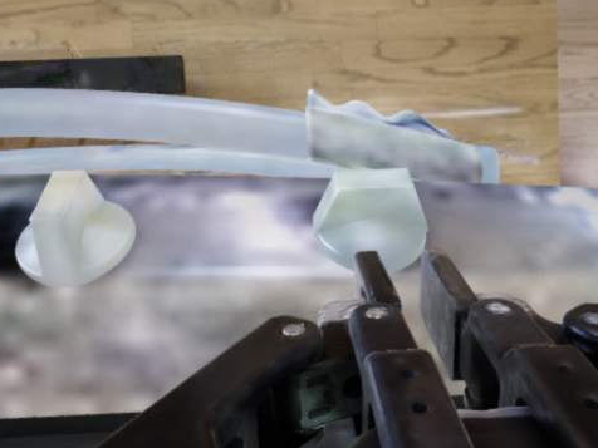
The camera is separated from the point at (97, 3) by 1.131 m.
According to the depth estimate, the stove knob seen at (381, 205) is 0.226 m from the camera.
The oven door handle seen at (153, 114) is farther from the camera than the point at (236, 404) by 0.205 m.
